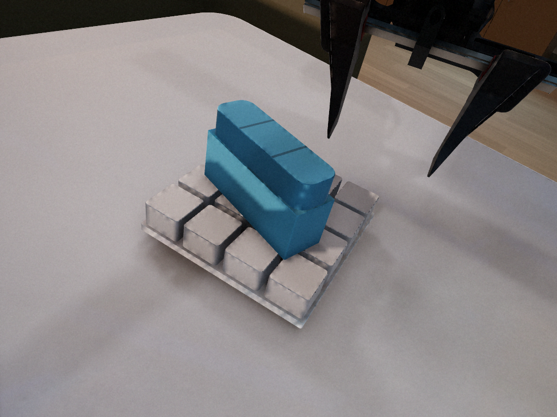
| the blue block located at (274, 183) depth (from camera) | 23.4 cm |
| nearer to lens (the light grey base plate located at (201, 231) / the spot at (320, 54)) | the light grey base plate located at (201, 231) |
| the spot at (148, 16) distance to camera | 145.6 cm |
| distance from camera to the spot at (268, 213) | 24.6 cm |
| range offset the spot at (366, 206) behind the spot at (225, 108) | 4.5 cm |
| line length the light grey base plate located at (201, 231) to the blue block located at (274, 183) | 5.8 cm |
